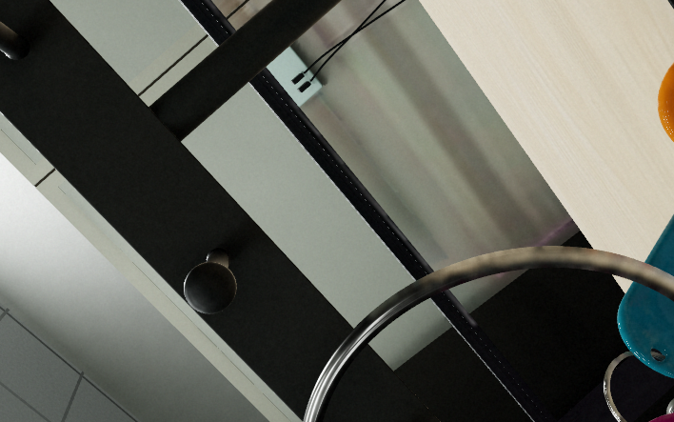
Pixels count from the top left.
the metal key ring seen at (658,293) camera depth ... 125mm
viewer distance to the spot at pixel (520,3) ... 315mm
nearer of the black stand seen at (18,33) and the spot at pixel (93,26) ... the black stand seen at (18,33)
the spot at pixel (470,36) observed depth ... 393mm
